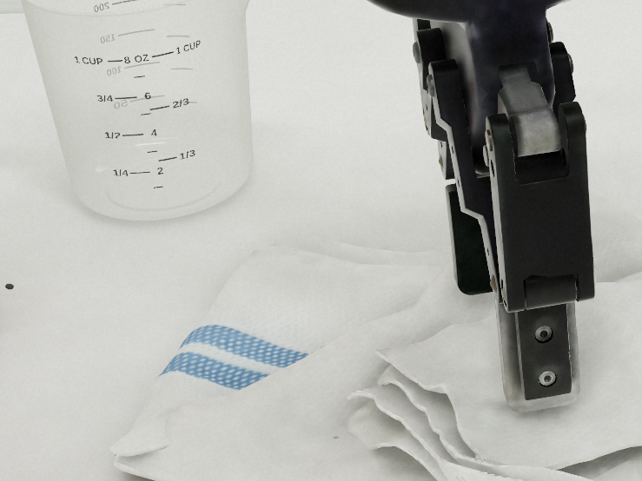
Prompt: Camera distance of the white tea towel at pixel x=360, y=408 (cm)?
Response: 77.2 centimeters

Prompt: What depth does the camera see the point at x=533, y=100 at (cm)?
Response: 67.5 centimeters

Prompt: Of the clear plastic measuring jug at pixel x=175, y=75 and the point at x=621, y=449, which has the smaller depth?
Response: The point at x=621, y=449

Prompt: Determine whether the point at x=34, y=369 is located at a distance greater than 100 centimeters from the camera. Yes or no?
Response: No

